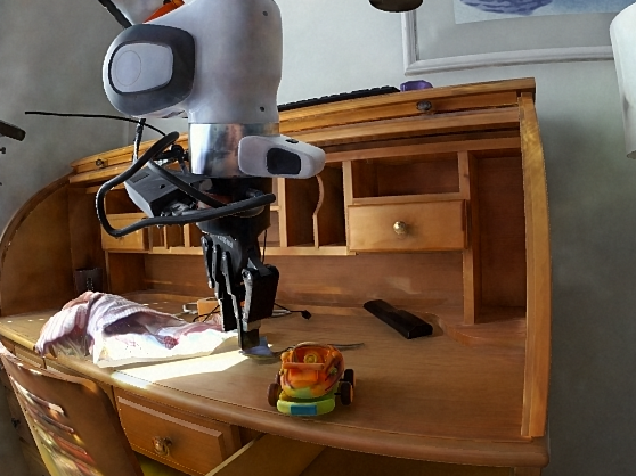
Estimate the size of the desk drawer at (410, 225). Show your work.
Physical size ≈ 21.2 cm
Endpoints: (347, 228), (467, 224)
Apparent size = √((467 - 347)² + (228 - 224)²) = 120 px
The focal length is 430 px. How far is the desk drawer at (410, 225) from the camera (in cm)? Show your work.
Distance from the camera = focal length · physical size / apparent size = 430 · 21.2 / 120 = 76.0 cm
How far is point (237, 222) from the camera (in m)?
0.374
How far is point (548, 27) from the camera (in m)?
0.849
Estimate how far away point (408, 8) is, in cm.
28.1
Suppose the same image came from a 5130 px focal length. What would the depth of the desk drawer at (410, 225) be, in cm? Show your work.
Distance from the camera = focal length · physical size / apparent size = 5130 · 21.2 / 120 = 906.3 cm
